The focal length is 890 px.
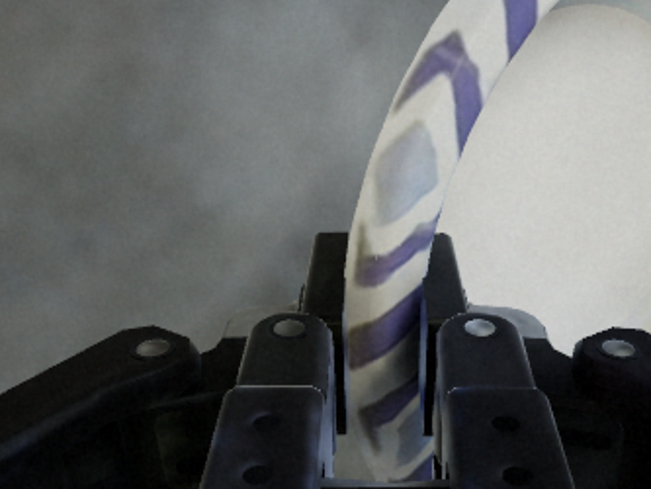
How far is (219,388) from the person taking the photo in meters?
0.123

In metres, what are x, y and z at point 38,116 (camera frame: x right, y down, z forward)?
(-0.059, -0.026, 0.187)

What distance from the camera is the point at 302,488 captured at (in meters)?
0.088

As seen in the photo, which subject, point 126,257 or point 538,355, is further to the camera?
point 126,257

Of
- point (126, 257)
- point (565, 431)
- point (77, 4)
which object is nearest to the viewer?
point (565, 431)

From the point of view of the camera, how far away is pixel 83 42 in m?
0.186

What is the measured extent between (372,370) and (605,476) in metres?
0.045

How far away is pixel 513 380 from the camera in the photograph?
0.367ft

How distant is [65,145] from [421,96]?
0.087 meters

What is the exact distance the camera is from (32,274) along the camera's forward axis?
0.198 m

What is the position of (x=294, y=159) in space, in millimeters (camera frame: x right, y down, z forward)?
(-8, -21, 220)

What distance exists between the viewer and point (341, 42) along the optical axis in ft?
0.705

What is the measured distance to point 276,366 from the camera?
117mm

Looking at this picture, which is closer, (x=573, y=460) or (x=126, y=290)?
(x=573, y=460)

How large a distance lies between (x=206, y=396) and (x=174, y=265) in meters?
0.095

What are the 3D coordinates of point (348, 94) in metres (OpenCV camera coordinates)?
(0.006, -0.037, 0.221)

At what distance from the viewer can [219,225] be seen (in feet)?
0.708

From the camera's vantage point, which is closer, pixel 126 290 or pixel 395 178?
pixel 395 178

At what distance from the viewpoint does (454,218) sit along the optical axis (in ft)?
0.637

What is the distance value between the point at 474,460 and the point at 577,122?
0.427 ft

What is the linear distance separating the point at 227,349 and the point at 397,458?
0.148 ft

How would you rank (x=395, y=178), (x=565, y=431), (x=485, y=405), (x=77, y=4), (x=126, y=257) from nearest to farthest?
(x=485, y=405) < (x=565, y=431) < (x=395, y=178) < (x=77, y=4) < (x=126, y=257)

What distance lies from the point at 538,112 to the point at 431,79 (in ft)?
0.212
